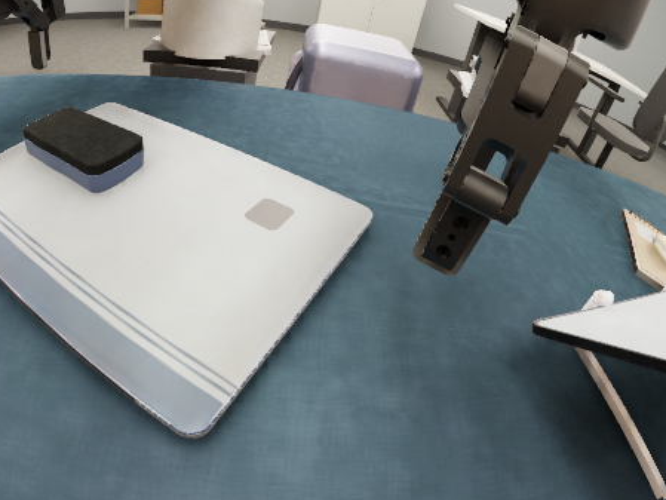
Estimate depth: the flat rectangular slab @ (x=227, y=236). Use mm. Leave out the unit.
256
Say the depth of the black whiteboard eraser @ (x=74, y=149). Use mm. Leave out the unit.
256
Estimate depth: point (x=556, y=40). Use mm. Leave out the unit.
117
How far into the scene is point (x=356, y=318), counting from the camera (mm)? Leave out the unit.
247
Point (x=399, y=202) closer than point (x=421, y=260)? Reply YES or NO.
NO
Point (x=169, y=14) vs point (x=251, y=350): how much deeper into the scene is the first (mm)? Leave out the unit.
303
